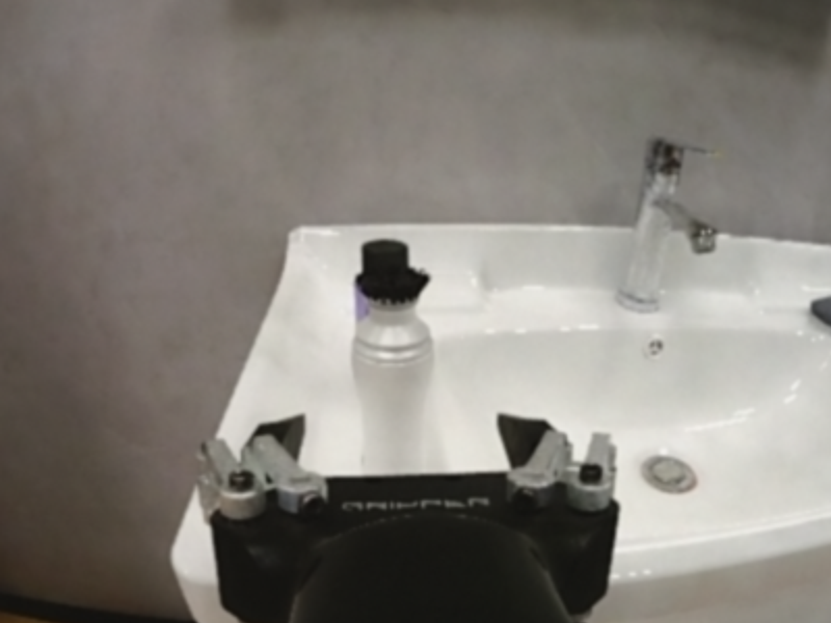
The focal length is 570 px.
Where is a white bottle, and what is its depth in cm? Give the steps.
Location: (385, 372)
Edge pixels: (355, 390), (429, 390)
Size in the image = 429 - 355 = 74 px
Real size ≈ 3.6 cm
Distance from the camera = focal length · real size / size in the image = 570 · 3.6 / 74 = 27.7 cm
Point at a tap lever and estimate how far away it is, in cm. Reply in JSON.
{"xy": [653, 152], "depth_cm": 50.5}
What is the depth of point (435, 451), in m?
0.375
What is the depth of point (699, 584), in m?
0.235
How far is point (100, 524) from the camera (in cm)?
88.9
